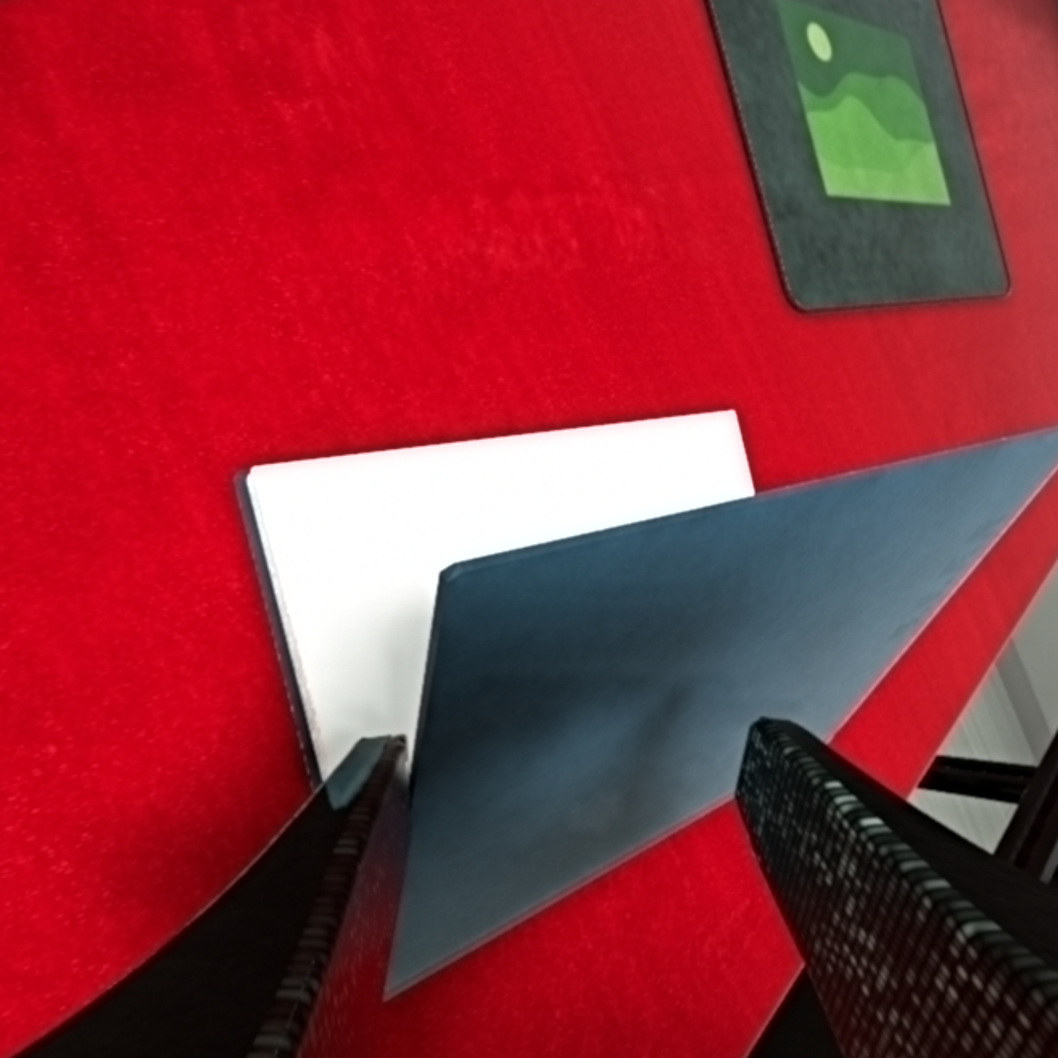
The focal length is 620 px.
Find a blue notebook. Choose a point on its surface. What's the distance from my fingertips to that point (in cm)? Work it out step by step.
Where the fingertips would meet: pixel (577, 765), depth ≈ 11.2 cm
Blue notebook: pixel (522, 661), depth ≈ 9.6 cm
Ahead = object depth − fingertip depth = 9.6 − 11.2 = -1.6 cm
Right of the fingertips ≈ -1.0 cm
Down from the fingertips ≈ -2.0 cm
Total distance = √(ahead² + right² + down²) = √((-1.6)² + (-1.0)² + (-2.0)²) = 2.7 cm
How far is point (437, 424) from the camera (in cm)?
22.1
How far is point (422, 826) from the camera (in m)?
0.12
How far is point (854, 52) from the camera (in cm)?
38.6
